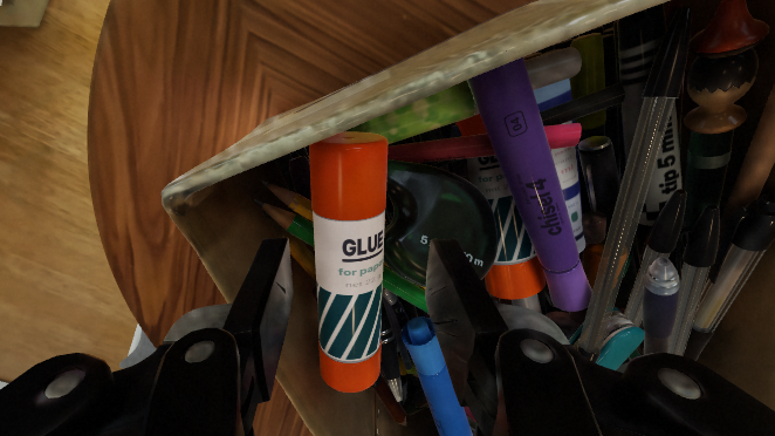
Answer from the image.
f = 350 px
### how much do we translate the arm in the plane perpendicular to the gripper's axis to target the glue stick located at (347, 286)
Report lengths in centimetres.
left 0.3, then down 1.9

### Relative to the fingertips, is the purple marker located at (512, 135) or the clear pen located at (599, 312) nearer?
purple marker

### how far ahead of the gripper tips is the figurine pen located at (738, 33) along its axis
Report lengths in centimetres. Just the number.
3.4

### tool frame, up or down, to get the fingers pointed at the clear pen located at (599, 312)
down

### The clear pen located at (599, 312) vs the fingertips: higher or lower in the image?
lower

